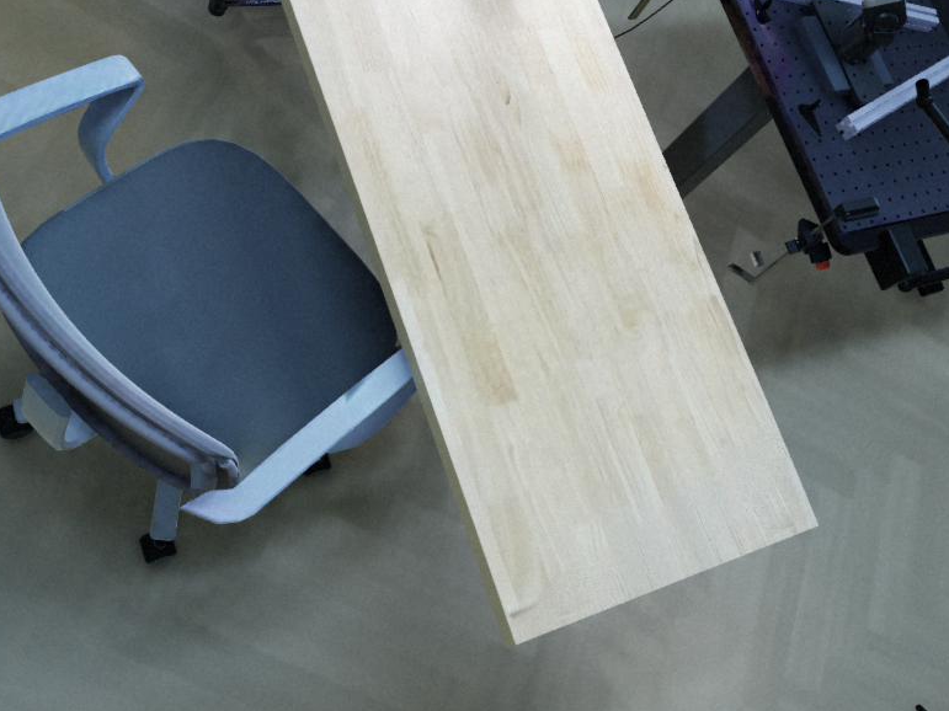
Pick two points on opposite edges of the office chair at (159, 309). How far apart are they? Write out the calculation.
True span ≈ 60.0 cm
Endpoints: (27, 86), (273, 499)
Span in the image = √((273 − 27)² + (499 − 86)²) = 481 px
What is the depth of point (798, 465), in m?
2.492
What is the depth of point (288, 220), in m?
1.661
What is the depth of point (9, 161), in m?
1.998
